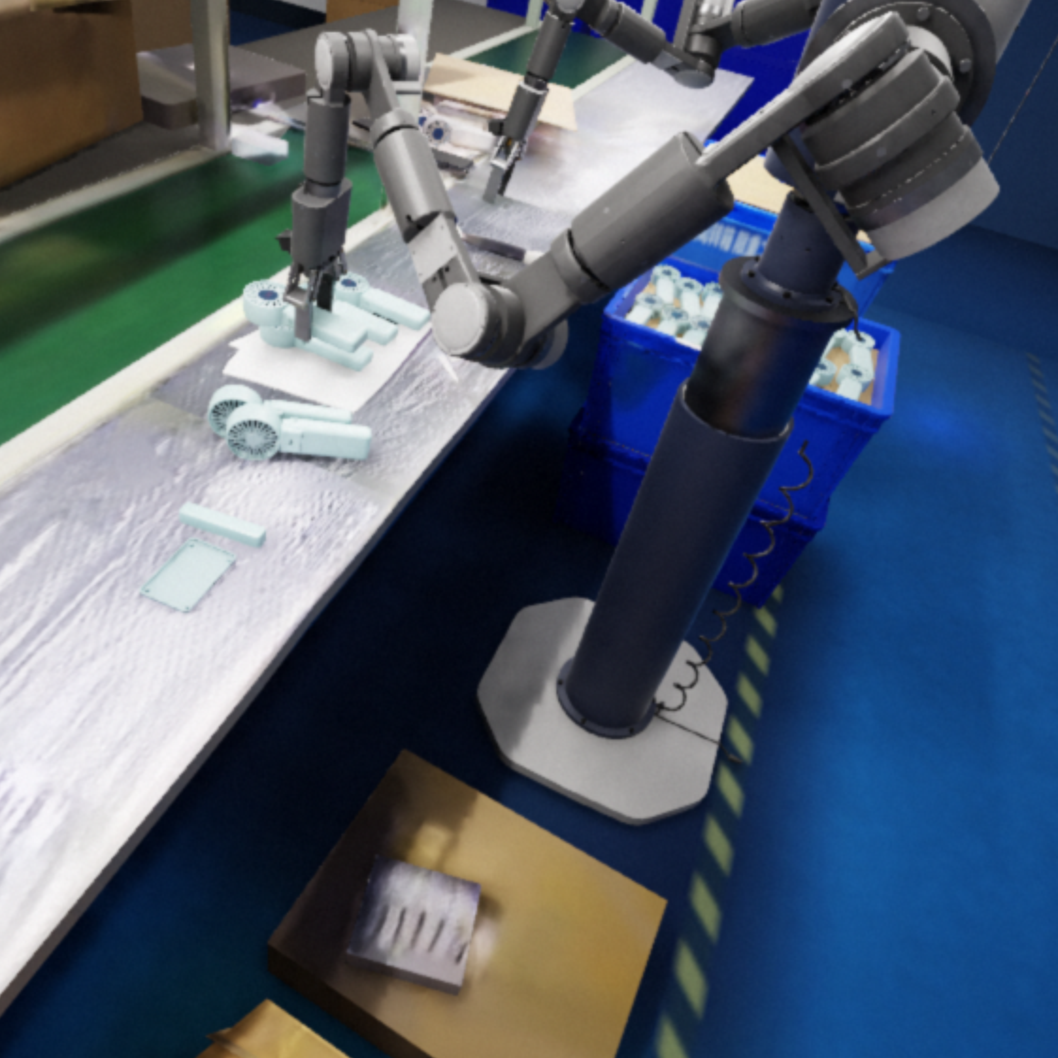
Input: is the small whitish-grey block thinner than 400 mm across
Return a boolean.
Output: true
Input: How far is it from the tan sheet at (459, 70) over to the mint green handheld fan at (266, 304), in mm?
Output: 1486 mm
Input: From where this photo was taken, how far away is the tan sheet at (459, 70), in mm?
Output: 2238 mm
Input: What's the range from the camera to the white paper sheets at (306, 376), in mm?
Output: 1179 mm
